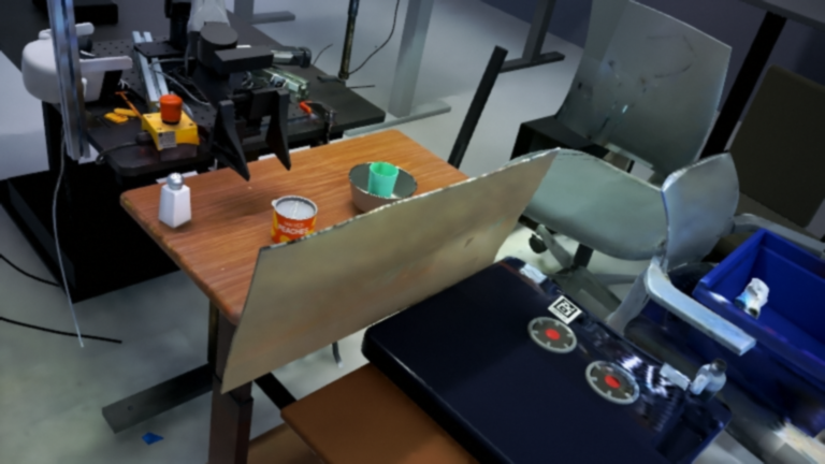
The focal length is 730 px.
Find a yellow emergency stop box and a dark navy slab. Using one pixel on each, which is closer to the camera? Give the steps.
Yellow emergency stop box: at (160, 131), depth ≈ 123.9 cm
Dark navy slab: at (487, 377), depth ≈ 111.1 cm
Comparison: 111.1 < 123.9
Closer to the camera: dark navy slab
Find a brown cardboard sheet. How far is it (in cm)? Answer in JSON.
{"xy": [292, 281], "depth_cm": 91.2}
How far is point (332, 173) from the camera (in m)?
1.33
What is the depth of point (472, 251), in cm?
128.2
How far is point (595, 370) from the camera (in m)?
1.17
